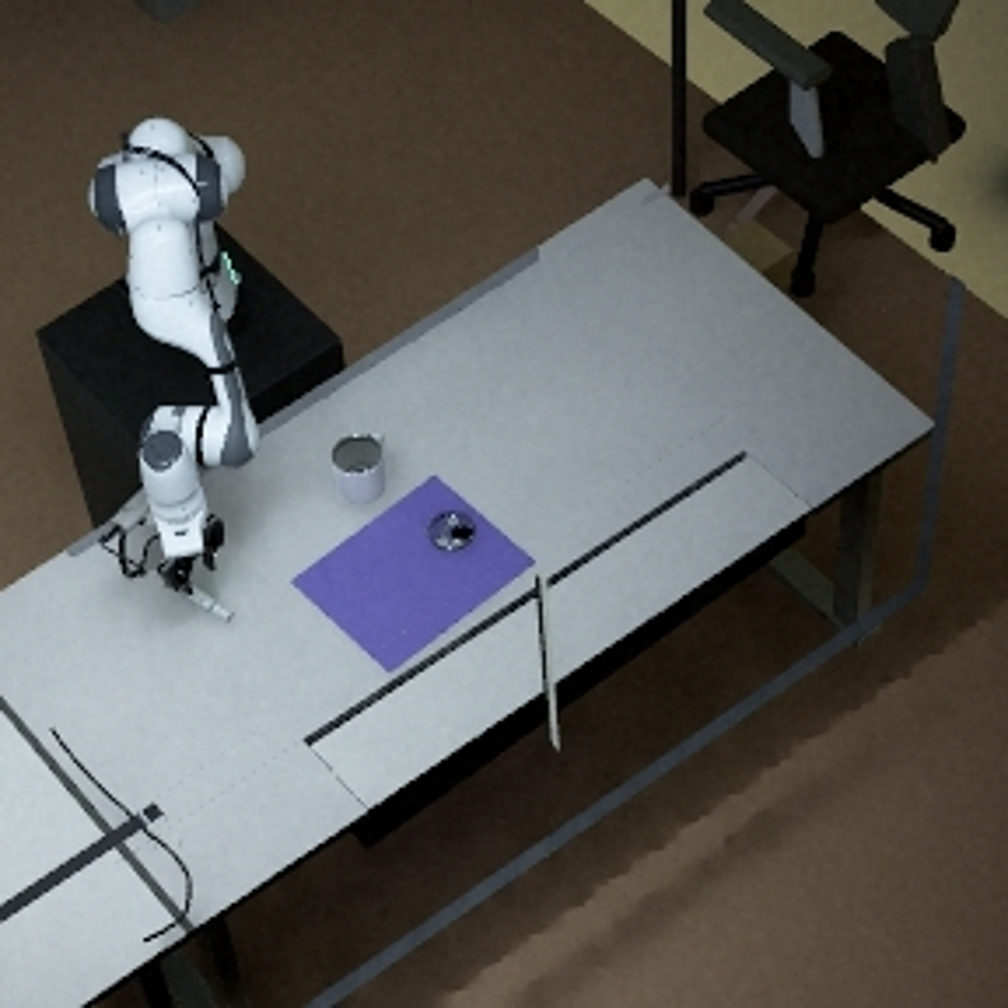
Input: Is the purple sheet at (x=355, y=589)'s width under 0.58 m?
Output: Yes
Input: what depth is the purple sheet at
Measure in m. A rough figure will do.
Output: 4.5
Input: How far is the chair at (x=831, y=134) from the white mug at (x=355, y=474) in m? A rough figure will do.
Output: 1.6
